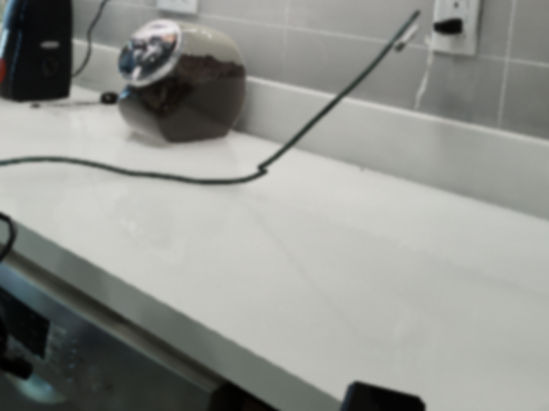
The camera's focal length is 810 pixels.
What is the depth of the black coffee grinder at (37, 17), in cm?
165.5
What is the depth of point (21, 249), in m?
0.952
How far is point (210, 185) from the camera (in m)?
1.146
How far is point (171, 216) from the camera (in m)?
1.003
